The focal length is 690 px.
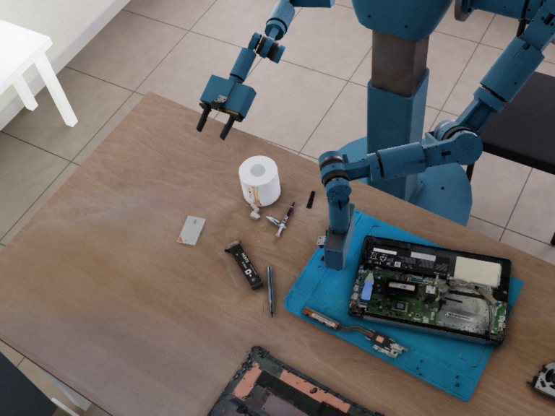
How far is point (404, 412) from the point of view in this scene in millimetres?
1520

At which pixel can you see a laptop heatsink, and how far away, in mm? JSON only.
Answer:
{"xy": [382, 341], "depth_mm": 1614}

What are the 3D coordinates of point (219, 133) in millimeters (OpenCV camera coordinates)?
(-174, -222, 2059)

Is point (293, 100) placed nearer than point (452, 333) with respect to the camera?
No

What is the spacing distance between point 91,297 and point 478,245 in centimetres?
100.2

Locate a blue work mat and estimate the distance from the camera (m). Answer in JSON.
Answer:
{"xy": [308, 287], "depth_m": 1.724}

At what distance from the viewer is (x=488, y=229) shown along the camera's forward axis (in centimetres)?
263.7

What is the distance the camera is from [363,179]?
2482 mm

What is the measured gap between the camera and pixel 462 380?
60.87 inches

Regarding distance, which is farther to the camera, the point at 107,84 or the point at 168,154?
the point at 107,84

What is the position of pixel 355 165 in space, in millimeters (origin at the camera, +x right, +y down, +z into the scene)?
(171, -95, 1512)

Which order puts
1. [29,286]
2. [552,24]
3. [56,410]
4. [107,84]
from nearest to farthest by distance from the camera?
[552,24] → [29,286] → [56,410] → [107,84]

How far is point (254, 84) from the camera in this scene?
3224 millimetres

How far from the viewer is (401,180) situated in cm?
223.0

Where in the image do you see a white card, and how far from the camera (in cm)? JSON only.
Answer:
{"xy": [191, 234], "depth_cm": 185.2}

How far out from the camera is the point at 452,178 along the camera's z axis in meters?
2.447

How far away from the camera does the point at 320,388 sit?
156.4 cm

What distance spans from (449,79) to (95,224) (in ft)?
6.153

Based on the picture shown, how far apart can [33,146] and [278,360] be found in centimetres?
198.6

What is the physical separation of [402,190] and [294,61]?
1244 millimetres
